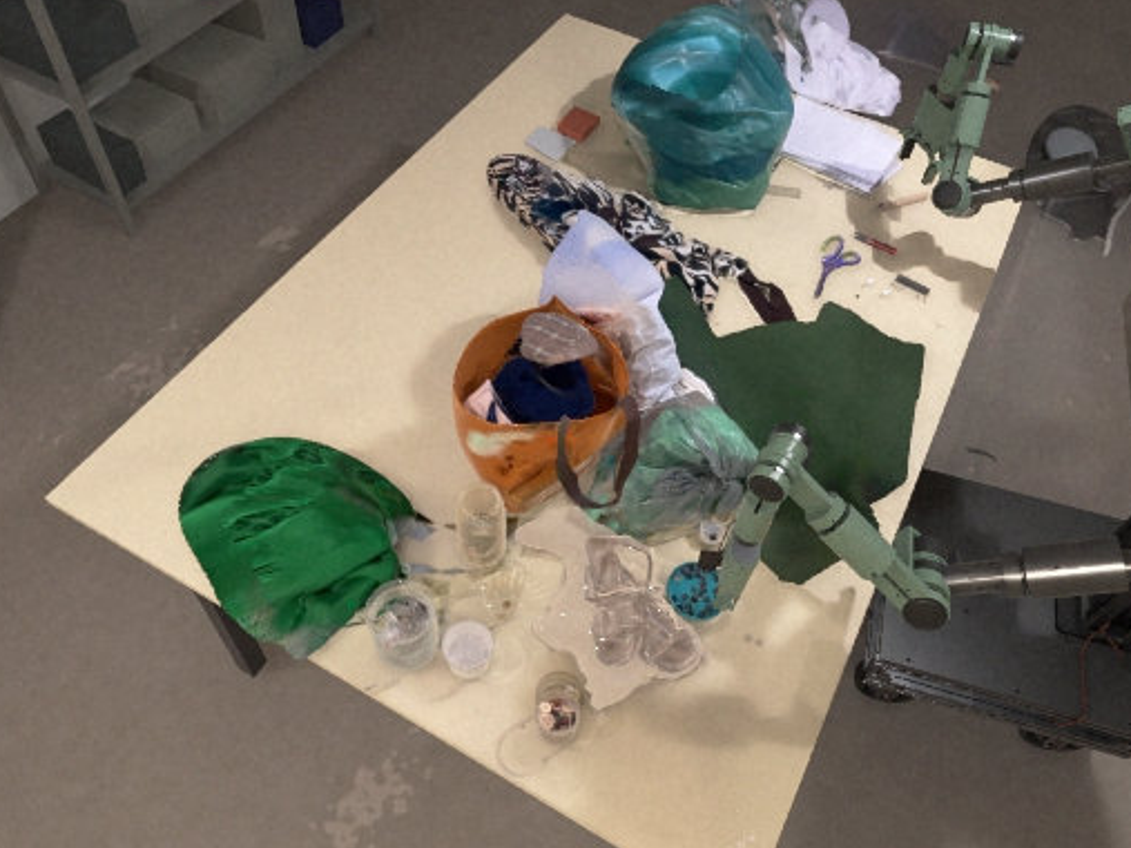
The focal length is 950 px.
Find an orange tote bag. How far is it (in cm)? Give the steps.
Location: (498, 460)
Endpoints: (459, 441), (628, 385)
Size in the image = √((628 - 459)² + (441 - 385)²) = 178 px
True size ≈ 28.1 cm
Distance from the camera = focal length × true size / size in the image = 950 × 28.1 / 178 = 150.0 cm
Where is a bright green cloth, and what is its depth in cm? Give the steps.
Location: (326, 534)
Endpoints: (214, 592), (370, 466)
Size in the image = √((370 - 214)² + (592 - 466)²) = 201 px
True size ≈ 32.0 cm
Distance from the camera = focal length × true size / size in the image = 950 × 32.0 / 201 = 151.2 cm
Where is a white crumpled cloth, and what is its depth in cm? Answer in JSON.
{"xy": [824, 34], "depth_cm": 259.0}
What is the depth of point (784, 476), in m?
1.251
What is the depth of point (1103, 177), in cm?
180.3
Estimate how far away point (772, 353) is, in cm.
189.8
